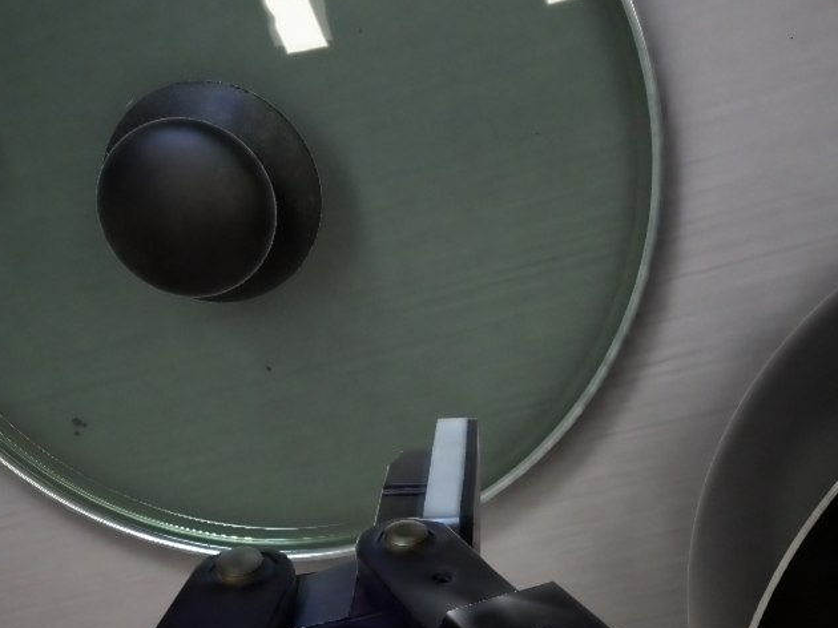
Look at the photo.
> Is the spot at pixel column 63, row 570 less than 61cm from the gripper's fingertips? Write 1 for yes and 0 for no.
1
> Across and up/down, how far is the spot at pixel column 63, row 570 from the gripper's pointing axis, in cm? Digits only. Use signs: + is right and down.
(-18.0, 11.7)
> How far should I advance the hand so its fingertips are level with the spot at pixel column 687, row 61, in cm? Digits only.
13.8
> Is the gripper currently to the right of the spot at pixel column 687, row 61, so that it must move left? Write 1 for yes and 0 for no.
0
